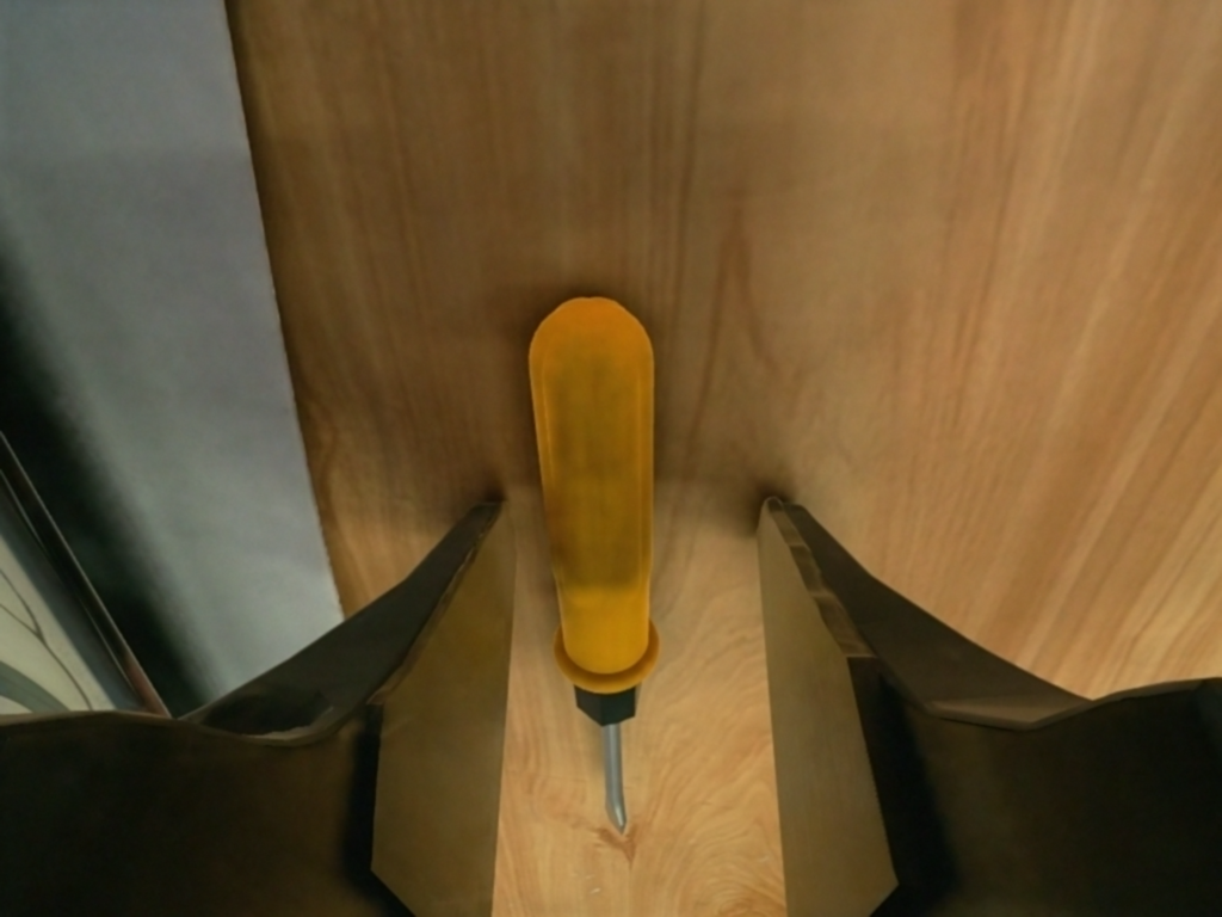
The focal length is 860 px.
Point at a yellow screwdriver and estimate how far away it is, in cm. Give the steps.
Pixel: (611, 536)
Endpoints: (552, 569), (652, 563)
Size in the image = √((652 - 552)² + (569 - 563)²) = 100 px
Real size ≈ 1.6 cm
Distance = focal length · real size / size in the image = 860 · 1.6 / 100 = 13.8 cm
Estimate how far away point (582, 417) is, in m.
0.113
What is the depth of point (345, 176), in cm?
10.6
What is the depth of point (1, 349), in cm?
12.0
